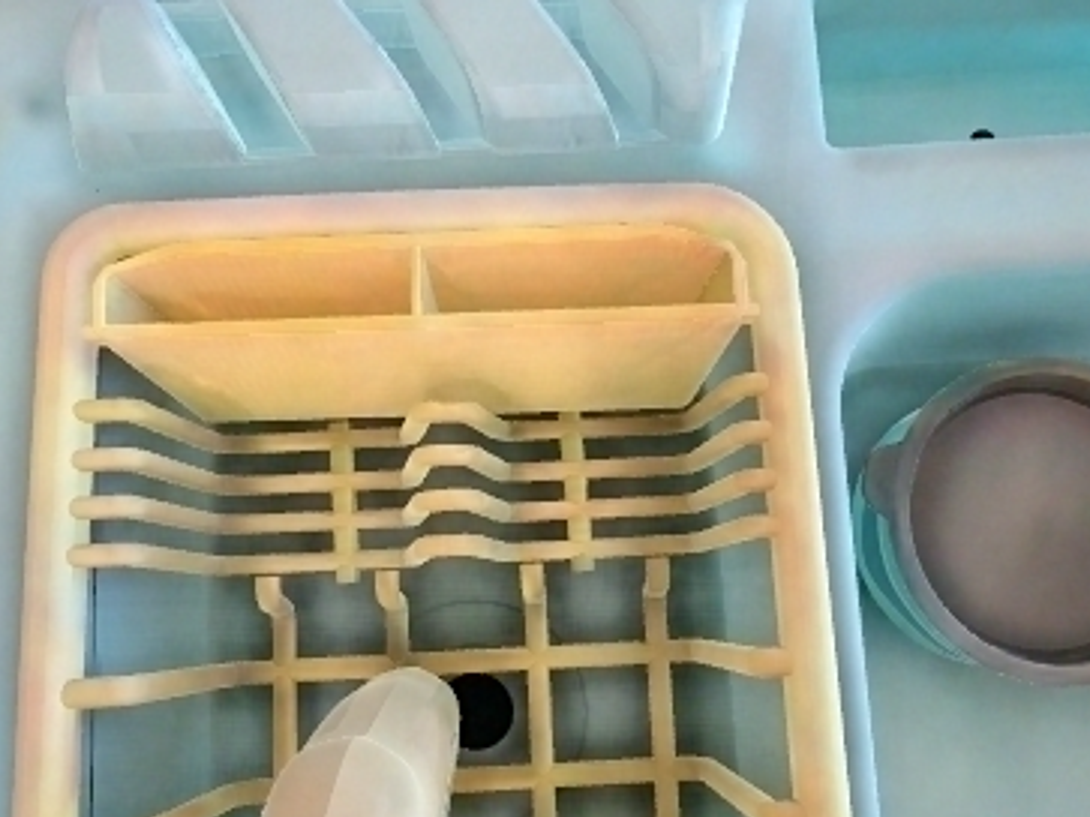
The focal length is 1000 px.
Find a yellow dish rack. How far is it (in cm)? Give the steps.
Position in the image: (635, 319)
Edge pixels: (27, 524), (822, 524)
Size in pixels = 822 - 27 = 795 px
Physical size ≈ 13.0 cm
Distance = focal length * physical size / size in pixels = 1000 * 13.0 / 795 = 16.4 cm
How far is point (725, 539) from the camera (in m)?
0.176
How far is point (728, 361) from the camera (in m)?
0.207
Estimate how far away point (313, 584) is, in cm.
22.2
